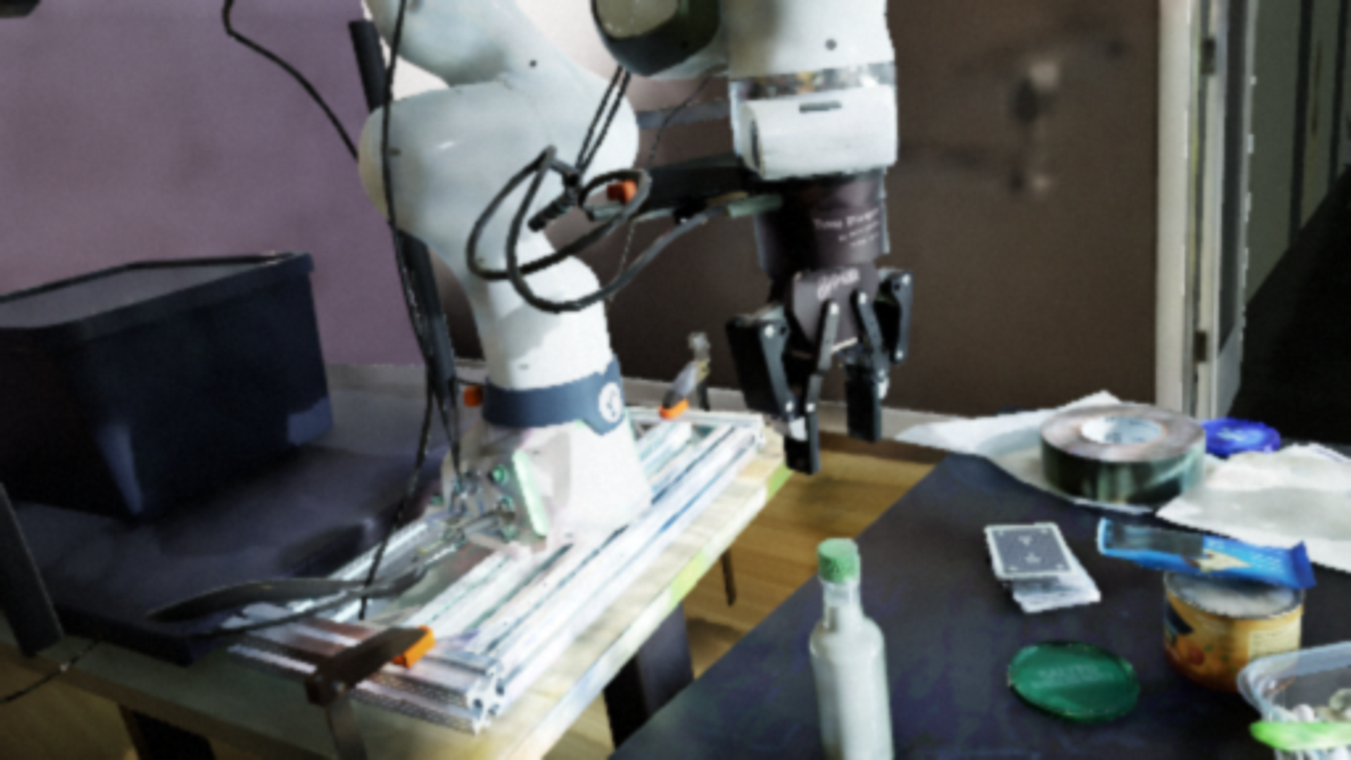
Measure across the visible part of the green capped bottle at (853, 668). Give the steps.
Real size ≈ 4.6 cm
Edge pixels: (813, 672), (886, 666)
Size in pixels = √((886 − 813)² + (672 − 666)²) = 73 px
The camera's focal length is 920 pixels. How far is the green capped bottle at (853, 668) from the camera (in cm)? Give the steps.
Depth = focal length × real size / size in pixels = 920 × 4.6 / 73 = 58.0 cm
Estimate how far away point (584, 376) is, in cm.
78.1
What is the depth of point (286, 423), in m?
1.164
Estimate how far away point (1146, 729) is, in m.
0.616
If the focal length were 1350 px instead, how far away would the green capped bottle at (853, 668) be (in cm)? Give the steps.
Depth = focal length × real size / size in pixels = 1350 × 4.6 / 73 = 85.1 cm
